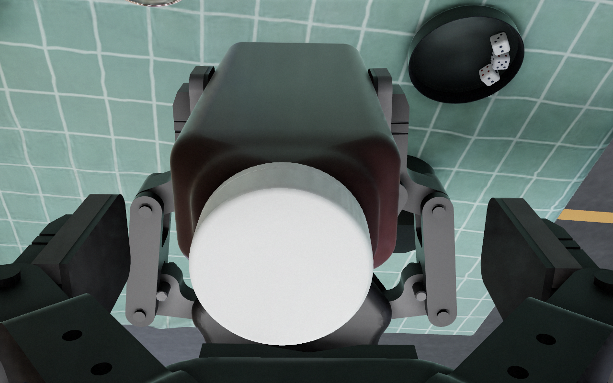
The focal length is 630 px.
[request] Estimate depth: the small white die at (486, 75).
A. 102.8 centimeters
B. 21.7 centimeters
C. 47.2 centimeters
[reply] C
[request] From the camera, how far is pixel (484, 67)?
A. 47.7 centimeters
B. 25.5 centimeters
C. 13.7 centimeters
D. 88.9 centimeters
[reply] A
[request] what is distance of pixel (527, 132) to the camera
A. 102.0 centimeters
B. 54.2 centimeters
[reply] B
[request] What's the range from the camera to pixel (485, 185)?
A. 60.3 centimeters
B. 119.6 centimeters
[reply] A
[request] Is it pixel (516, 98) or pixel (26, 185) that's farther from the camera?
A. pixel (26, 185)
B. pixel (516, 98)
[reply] A
